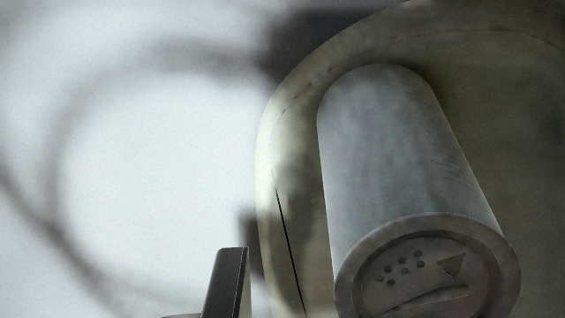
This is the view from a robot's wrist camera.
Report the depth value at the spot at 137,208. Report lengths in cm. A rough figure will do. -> 25
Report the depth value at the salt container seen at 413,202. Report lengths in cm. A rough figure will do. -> 15
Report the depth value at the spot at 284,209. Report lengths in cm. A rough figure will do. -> 25
